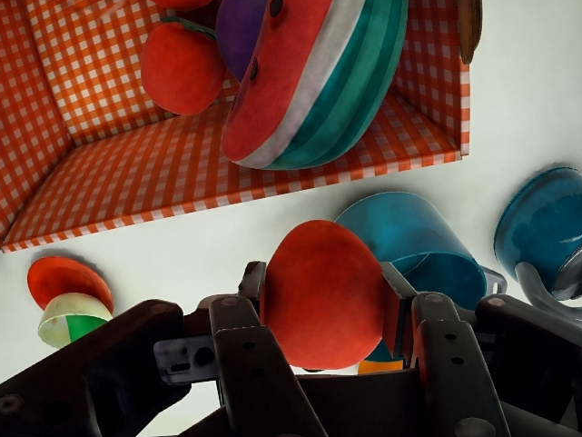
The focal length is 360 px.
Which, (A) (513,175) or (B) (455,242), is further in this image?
(A) (513,175)

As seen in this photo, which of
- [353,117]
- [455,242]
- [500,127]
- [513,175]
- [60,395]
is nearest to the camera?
[60,395]

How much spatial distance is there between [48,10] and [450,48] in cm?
23.5

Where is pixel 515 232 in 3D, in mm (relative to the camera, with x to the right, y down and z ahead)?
(194, 12, 269)

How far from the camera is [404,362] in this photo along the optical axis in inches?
3.93

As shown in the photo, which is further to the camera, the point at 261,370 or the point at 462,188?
the point at 462,188

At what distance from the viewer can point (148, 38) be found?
0.156m

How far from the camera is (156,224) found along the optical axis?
0.277m

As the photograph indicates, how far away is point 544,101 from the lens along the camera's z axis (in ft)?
0.754

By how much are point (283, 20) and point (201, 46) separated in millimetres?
70

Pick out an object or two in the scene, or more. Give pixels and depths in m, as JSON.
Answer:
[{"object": "red toy fruit", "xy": [172, 76], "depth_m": 0.157}, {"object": "teal kettle", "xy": [520, 233], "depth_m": 0.263}, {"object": "toy watermelon slice", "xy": [300, 61], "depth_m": 0.100}, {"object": "cream bowl", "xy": [78, 305], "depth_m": 0.272}]

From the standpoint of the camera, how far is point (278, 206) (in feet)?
0.898

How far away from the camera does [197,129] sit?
0.648ft

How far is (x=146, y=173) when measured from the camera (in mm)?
174

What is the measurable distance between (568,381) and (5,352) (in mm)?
613

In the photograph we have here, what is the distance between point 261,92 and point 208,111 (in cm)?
11.5

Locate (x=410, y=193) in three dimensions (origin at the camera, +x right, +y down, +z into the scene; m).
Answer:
(0.092, -0.019, 0.263)

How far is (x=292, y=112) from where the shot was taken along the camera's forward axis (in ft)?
0.347
